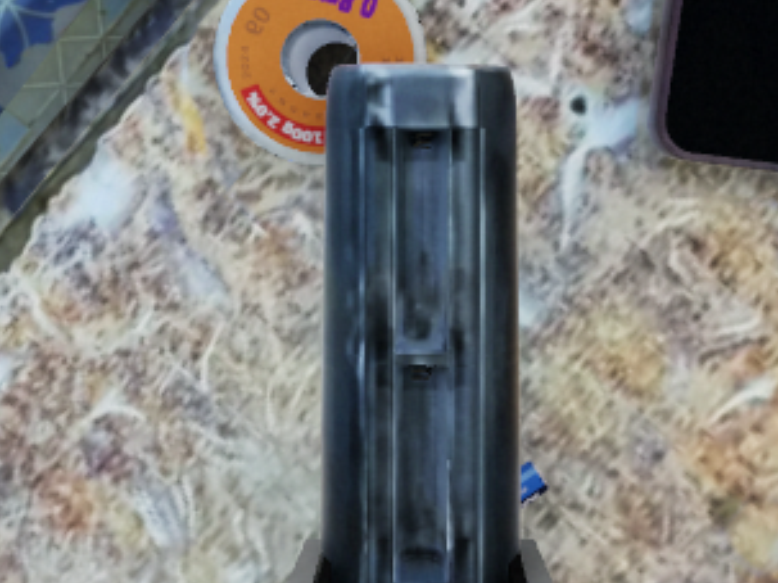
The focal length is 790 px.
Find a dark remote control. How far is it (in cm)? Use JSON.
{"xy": [401, 435], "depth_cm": 17.5}
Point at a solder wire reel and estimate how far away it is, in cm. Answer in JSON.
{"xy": [260, 60], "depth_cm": 19.8}
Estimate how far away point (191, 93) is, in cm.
23.9
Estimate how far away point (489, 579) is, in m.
0.17
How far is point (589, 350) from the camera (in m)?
0.24
